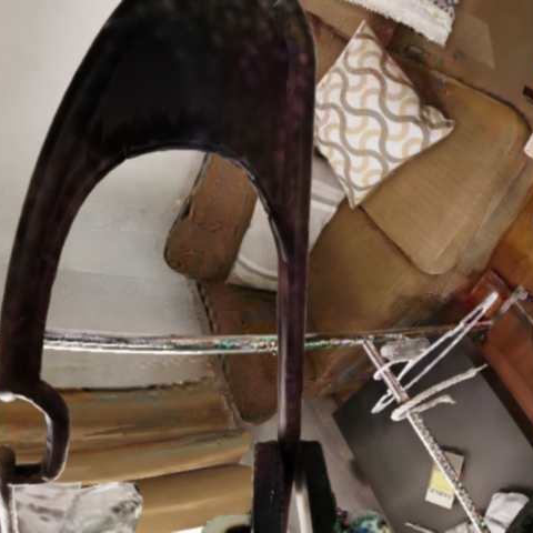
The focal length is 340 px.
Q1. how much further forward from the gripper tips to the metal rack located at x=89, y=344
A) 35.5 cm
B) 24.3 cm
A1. B)

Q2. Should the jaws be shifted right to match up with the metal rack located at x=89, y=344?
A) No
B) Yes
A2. A)

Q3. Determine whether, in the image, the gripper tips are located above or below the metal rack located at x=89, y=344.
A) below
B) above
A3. A)

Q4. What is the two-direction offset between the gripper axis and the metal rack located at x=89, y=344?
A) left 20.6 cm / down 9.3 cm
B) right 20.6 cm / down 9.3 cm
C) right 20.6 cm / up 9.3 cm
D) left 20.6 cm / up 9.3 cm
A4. A)

